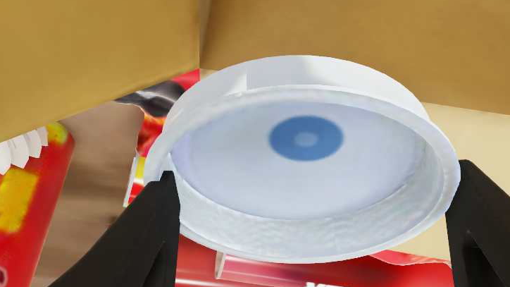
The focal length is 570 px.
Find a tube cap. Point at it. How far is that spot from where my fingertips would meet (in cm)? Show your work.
Where the fingertips would meet: at (312, 183), depth ≈ 12.4 cm
Tube cap: at (355, 187), depth ≈ 13.6 cm
Forward = object depth - fingertip depth = 13.6 - 12.4 = 1.2 cm
Right of the fingertips ≈ 1.1 cm
Down from the fingertips ≈ 0.2 cm
Distance = sqrt(forward^2 + right^2 + down^2) = sqrt(1.2^2 + 1.1^2 + 0.2^2) = 1.6 cm
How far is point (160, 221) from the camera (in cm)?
10.8
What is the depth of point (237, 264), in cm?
47.2
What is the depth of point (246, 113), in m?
0.115
